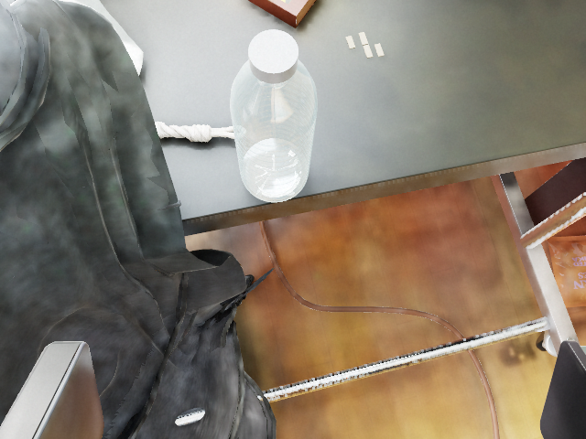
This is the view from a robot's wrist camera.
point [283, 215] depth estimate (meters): 0.577
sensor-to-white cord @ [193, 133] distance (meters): 0.536
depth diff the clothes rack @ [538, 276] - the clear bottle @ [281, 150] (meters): 0.452
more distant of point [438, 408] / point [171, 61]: point [438, 408]
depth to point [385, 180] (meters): 0.544
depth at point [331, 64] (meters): 0.578
